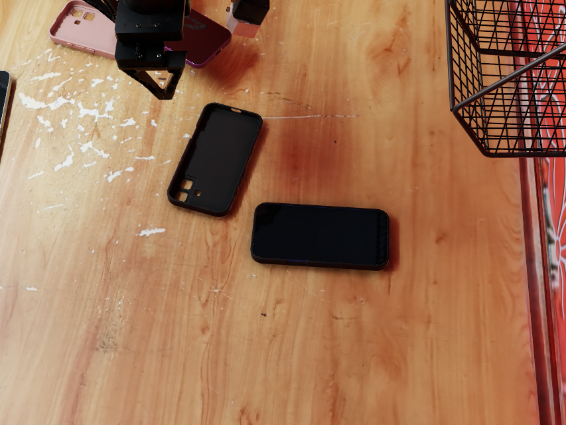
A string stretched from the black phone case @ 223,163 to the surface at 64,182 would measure 18 cm.
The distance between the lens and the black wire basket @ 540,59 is 55 cm.
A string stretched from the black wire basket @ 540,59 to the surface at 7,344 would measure 58 cm.
